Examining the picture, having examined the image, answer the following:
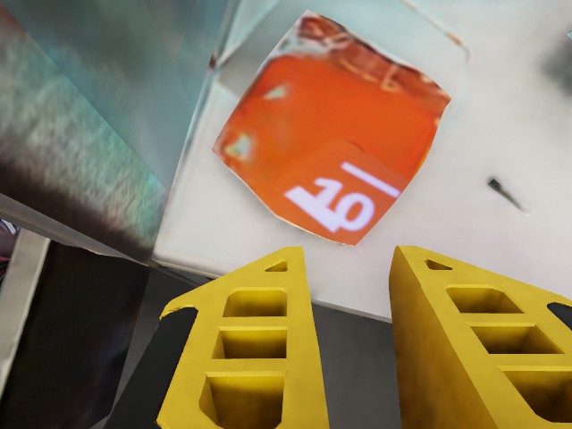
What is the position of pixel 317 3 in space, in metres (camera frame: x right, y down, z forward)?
(0.013, -0.087, 0.182)

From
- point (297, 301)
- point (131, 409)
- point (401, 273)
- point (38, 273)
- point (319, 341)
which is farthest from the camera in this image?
point (319, 341)

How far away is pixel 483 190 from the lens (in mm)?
161

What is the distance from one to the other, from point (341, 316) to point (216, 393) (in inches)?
27.49

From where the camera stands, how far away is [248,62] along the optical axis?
0.175 m

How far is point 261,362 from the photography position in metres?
0.062

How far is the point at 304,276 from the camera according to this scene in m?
0.086

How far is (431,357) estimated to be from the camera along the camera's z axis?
0.247 feet

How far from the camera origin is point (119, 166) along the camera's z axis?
118mm

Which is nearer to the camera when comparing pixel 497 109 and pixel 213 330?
pixel 213 330

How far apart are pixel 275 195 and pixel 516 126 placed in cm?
9.6

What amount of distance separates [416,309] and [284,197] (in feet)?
0.250

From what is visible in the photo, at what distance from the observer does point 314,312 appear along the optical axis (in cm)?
74.0

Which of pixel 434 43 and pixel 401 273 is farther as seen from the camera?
pixel 434 43

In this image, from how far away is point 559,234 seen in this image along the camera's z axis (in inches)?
6.20

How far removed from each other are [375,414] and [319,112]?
2.150 ft

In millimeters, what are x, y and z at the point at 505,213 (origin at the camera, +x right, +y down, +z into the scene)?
(79, 0, 159)
